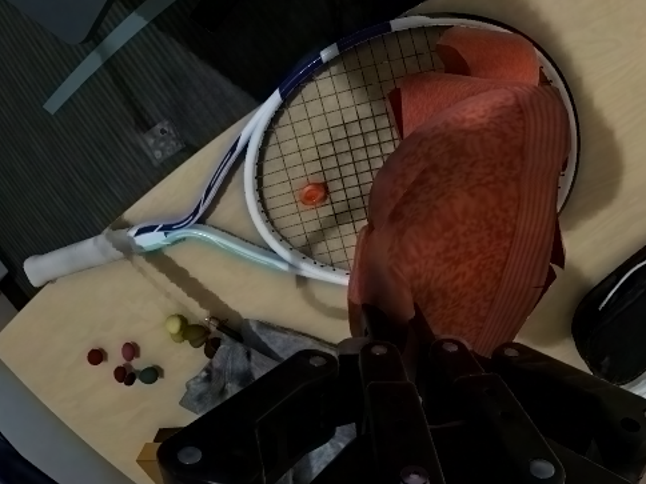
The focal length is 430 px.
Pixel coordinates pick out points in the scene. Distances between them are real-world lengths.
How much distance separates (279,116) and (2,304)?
1.579 metres

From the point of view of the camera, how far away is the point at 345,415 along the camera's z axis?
0.384ft

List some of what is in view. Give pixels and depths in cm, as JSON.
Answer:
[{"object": "tennis racket", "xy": [87, 256], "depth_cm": 46.5}, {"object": "orange towel", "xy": [487, 234], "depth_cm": 16.5}, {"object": "black pouch", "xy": [641, 339], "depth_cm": 42.5}]

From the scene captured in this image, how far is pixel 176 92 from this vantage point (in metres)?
1.124

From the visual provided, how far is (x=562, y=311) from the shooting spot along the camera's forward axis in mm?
485

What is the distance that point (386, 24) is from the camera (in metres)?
0.349

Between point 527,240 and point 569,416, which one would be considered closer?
point 569,416

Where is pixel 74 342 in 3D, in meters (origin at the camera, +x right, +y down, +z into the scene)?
(-0.379, 0.149, 0.565)

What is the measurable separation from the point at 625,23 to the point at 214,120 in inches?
40.78

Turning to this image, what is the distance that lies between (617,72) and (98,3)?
556 mm

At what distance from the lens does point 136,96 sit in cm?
113.1

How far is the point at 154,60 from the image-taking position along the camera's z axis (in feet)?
3.561

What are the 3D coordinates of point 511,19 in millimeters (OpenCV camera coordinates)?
(185, -220, 354)

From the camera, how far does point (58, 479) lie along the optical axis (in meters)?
1.181

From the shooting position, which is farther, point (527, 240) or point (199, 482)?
point (527, 240)

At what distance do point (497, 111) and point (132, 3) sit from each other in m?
1.224

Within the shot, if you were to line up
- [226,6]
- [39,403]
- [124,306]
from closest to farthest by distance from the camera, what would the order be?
[124,306] < [226,6] < [39,403]

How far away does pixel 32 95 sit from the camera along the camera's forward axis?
1.132 m
